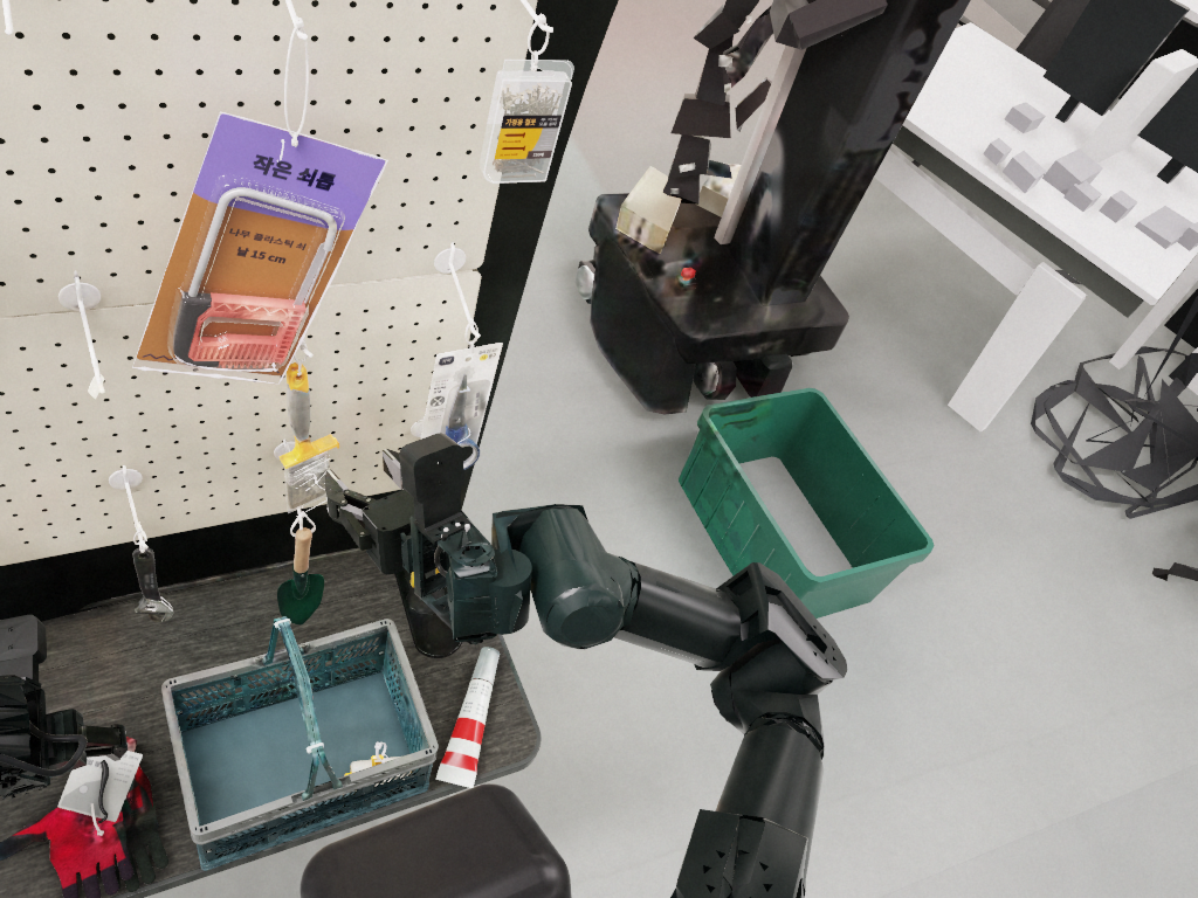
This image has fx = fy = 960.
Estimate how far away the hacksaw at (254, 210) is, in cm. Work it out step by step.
Real size ≈ 13.6 cm
Edge pixels: (195, 183), (345, 253)
Apparent size = sqrt((345 - 195)^2 + (253 - 183)^2) = 166 px
Distance from the camera = focal length * real size / apparent size = 960 * 13.6 / 166 = 78.7 cm
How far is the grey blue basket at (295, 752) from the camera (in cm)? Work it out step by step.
Real size ≈ 24.5 cm
Edge pixels: (265, 653), (327, 826)
Apparent size = sqrt((327 - 265)^2 + (826 - 653)^2) = 184 px
Distance from the camera = focal length * real size / apparent size = 960 * 24.5 / 184 = 127.8 cm
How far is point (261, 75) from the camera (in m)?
0.765
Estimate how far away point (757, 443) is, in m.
2.822
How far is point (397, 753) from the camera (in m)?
1.356
